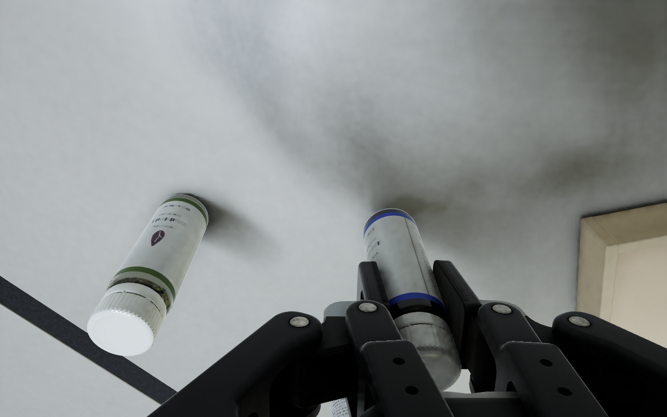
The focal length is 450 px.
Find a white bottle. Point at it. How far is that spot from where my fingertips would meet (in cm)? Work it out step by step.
Where the fingertips would meet: pixel (402, 284), depth ~ 16.7 cm
White bottle: pixel (176, 243), depth ~ 18.4 cm
Forward = object depth - fingertip depth = 18.4 - 16.7 = 1.7 cm
Right of the fingertips ~ -9.1 cm
Down from the fingertips ~ -1.4 cm
Straight-line distance = sqrt(forward**2 + right**2 + down**2) = sqrt(1.7**2 + (-9.1)**2 + (-1.4)**2) = 9.4 cm
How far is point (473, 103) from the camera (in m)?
0.193
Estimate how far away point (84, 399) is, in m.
0.295
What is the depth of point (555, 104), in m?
0.193
